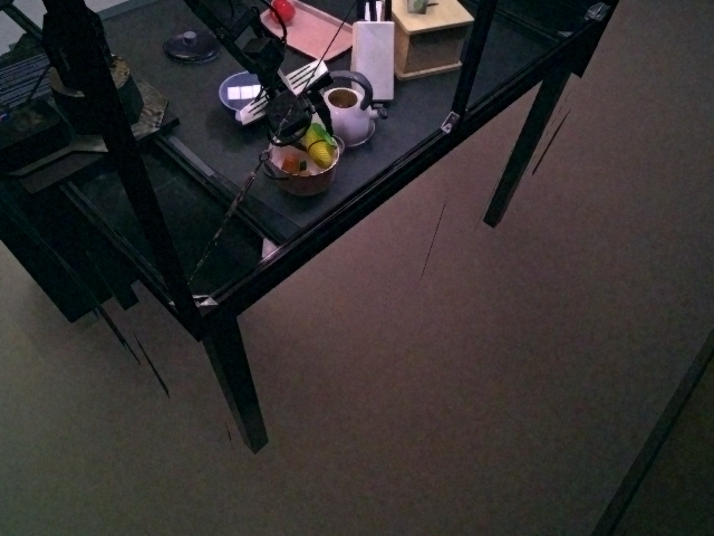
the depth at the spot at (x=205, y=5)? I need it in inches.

25.0 inches

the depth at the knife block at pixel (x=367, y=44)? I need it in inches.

37.0 inches

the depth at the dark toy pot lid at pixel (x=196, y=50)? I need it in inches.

41.0 inches

